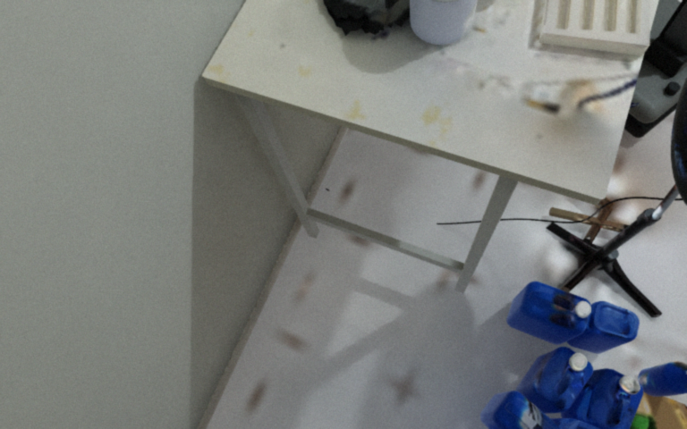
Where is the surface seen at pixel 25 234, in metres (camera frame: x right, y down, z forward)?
(-0.468, 0.030, 0.756)

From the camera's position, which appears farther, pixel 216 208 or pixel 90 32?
pixel 216 208

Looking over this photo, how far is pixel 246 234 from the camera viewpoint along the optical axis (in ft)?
4.952

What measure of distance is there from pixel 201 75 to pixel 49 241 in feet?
1.424

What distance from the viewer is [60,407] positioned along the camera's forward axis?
0.966 metres

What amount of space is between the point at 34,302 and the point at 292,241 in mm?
1120

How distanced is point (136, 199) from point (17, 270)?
25.4 centimetres

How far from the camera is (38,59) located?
68.1cm

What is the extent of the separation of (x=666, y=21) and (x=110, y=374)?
2.137m

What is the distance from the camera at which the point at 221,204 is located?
4.262 ft

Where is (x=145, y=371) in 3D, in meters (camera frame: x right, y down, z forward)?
(-0.471, 0.373, 1.220)

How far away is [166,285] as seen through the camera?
1.181m

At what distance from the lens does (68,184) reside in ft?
2.629

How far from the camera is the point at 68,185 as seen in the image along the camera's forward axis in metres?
0.802

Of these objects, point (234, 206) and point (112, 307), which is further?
point (234, 206)

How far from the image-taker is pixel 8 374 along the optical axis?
0.816 meters

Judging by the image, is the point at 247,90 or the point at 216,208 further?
the point at 216,208

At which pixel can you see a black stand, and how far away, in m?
[603,255], 1.683 m
